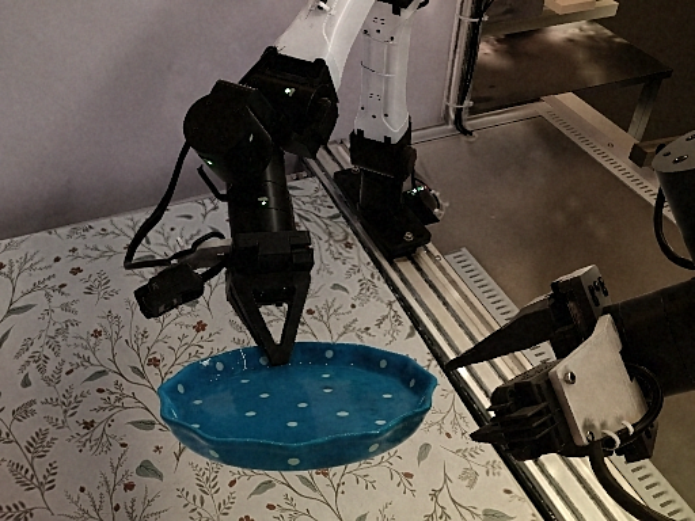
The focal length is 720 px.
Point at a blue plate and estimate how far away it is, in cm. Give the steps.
Pixel: (236, 409)
Opposite edges: (160, 416), (433, 397)
Apparent size = sqrt((433 - 160)**2 + (416 - 397)**2) = 274 px
Real size ~ 18.2 cm
Distance = focal length * real size / apparent size = 720 * 18.2 / 274 = 47.8 cm
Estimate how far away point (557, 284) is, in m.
0.40
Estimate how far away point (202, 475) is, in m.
0.75
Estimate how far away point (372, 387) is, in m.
0.55
